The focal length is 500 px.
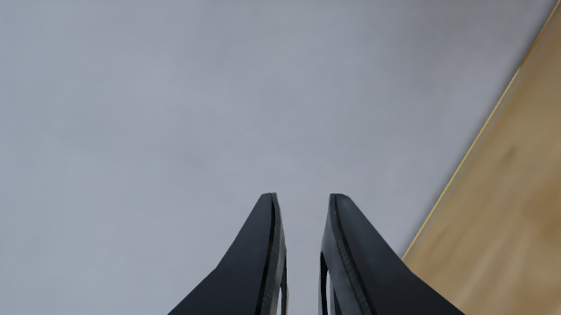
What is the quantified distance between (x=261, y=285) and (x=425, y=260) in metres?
0.502

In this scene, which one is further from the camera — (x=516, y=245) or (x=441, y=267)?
(x=441, y=267)

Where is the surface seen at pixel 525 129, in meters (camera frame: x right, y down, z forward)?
(0.234, -0.027, 0.479)

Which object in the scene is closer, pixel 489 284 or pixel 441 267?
pixel 489 284

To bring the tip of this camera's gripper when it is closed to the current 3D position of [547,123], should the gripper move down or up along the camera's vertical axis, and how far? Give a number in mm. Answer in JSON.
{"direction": "up", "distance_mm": 45}

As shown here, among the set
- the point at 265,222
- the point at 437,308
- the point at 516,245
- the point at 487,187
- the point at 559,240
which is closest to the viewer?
the point at 437,308

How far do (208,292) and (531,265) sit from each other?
0.452 meters

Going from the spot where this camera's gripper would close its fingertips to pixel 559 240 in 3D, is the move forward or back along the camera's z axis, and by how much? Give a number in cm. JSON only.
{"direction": "forward", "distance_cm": 32.4}

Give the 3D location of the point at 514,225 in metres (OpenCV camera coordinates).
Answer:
(0.218, 0.063, 0.467)

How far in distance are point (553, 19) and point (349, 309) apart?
0.506 meters

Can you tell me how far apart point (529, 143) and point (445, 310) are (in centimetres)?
46.3

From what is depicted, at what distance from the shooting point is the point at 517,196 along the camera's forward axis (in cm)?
47.0

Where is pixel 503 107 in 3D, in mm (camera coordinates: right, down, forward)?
(224, -51, 502)

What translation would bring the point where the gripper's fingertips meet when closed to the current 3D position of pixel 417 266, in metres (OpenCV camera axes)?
(0.144, 0.105, 0.435)

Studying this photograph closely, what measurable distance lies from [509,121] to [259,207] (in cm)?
46.1

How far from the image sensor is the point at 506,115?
498 millimetres

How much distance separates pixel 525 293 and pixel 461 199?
4.37 inches

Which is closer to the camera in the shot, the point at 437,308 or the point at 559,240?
the point at 437,308

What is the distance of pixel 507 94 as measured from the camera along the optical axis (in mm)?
502

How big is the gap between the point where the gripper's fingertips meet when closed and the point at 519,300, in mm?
416

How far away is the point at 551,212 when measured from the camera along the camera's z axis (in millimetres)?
442

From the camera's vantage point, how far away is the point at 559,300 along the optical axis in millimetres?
421

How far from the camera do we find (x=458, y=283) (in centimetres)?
49.9

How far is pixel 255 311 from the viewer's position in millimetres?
62

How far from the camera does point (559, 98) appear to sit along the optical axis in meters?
0.459

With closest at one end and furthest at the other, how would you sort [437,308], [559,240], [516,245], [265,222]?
[437,308], [265,222], [559,240], [516,245]

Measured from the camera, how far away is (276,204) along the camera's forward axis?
0.099m
